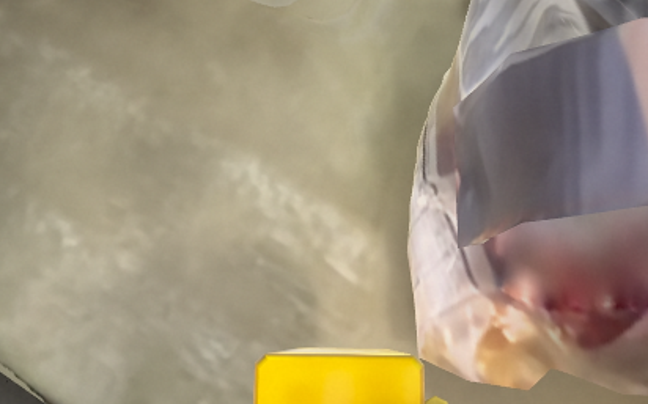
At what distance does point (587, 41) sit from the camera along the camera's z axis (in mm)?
139

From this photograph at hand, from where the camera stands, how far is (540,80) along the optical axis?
14.6 cm

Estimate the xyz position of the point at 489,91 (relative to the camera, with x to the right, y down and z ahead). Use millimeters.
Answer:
(48, -32, 167)

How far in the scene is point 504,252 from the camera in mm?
222

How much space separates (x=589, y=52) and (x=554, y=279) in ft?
0.330

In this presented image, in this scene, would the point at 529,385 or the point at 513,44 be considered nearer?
the point at 513,44

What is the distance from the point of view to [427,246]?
25.1 cm

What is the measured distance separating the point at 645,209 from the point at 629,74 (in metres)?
0.068

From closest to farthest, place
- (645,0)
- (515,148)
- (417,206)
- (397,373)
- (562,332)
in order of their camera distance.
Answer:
(397,373) < (515,148) < (645,0) < (562,332) < (417,206)

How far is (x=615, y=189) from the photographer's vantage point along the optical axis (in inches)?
4.80

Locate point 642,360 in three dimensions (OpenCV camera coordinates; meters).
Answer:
(0.107, 0.053, 0.191)

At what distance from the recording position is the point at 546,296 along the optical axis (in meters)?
0.215

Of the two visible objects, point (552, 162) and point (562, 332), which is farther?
point (562, 332)

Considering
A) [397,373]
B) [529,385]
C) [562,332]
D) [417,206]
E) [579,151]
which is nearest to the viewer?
[397,373]

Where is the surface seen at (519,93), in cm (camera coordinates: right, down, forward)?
(5.2, -2.9, 15.2)

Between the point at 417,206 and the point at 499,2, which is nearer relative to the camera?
the point at 499,2

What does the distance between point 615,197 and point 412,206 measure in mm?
145

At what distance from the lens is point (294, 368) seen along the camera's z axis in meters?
0.104

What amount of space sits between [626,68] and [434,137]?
0.132 meters

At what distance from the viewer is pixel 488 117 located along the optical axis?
0.168 m

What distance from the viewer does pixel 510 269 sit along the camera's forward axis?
222 mm

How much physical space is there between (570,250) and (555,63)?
8.5cm

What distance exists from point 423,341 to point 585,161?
13.4cm
